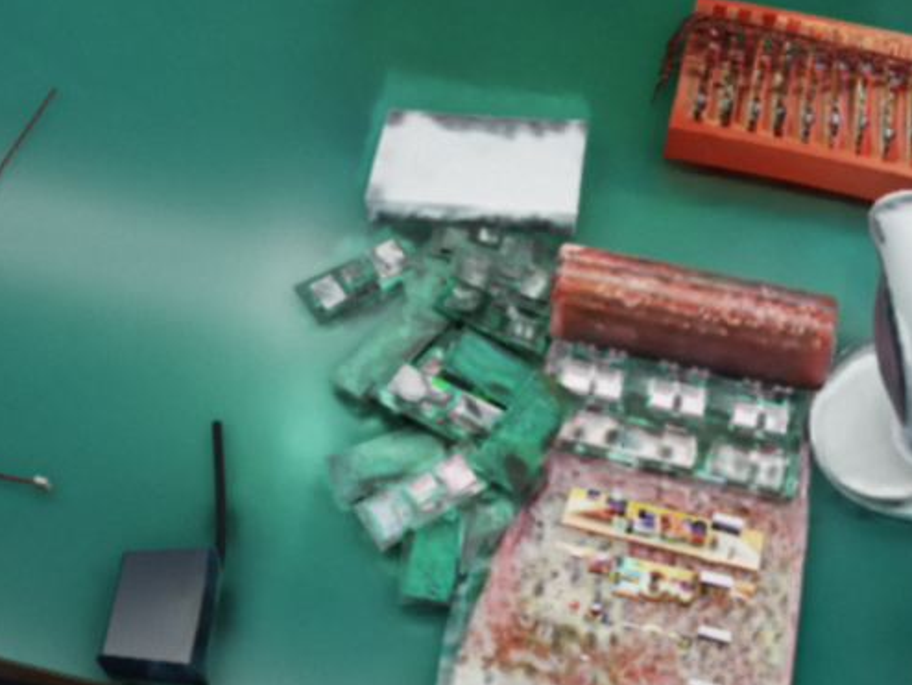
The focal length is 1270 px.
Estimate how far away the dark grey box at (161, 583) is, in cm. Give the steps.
Actual size ≈ 4.7 cm
Edges: (114, 578), (219, 589)
Size in pixels = √((219 - 114)² + (589 - 578)²) = 106 px
Distance from the camera = focal length · actual size / size in pixels = 1270 · 4.7 / 106 = 56.3 cm
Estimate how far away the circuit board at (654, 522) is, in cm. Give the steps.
Actual size ≈ 10.2 cm
Edges: (568, 501), (760, 548)
Size in pixels = √((760 - 568)² + (548 - 501)²) = 198 px
Distance from the camera = focal length · actual size / size in pixels = 1270 · 10.2 / 198 = 65.4 cm
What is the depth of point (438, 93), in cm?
84.2
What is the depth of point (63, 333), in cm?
70.0
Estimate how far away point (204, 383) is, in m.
0.690
